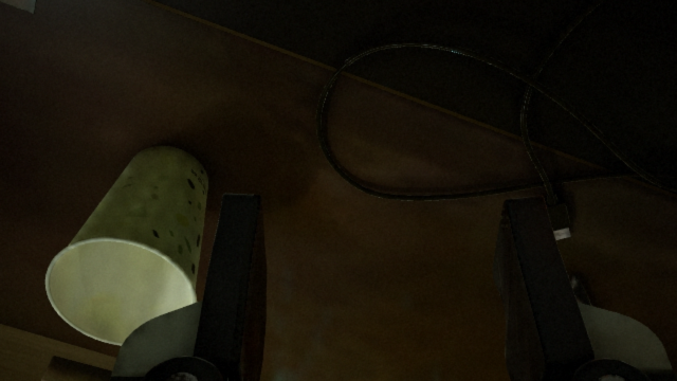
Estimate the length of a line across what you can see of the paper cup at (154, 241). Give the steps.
Real size ≈ 12.9 cm
Opposite edges: (83, 333), (207, 176)
Size in pixels = √((207 - 83)² + (333 - 176)²) = 200 px
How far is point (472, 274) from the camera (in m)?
0.584
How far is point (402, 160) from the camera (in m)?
0.526
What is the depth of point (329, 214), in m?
0.559
